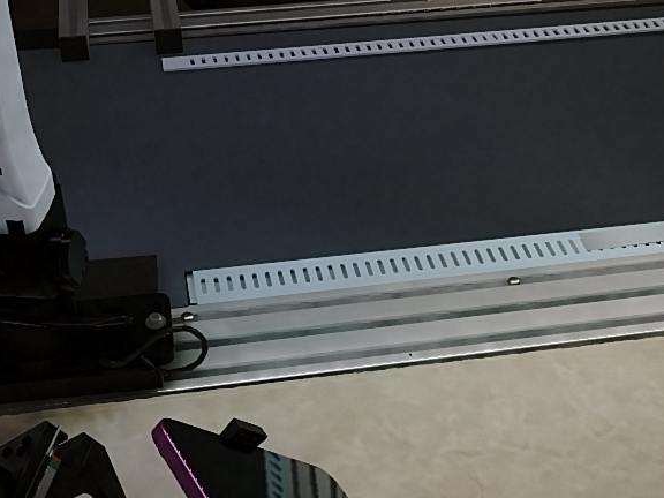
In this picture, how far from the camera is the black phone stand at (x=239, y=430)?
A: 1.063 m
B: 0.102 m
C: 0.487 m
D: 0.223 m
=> C
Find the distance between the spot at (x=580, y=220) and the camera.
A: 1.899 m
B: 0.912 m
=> B
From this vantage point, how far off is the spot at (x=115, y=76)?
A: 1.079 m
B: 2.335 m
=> A
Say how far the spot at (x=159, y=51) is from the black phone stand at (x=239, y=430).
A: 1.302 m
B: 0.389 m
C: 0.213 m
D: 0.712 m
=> D
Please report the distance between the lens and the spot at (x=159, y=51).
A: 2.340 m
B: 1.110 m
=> B
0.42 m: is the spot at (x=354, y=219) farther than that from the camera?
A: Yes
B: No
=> A
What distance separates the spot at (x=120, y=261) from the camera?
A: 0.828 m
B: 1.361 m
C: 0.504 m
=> A
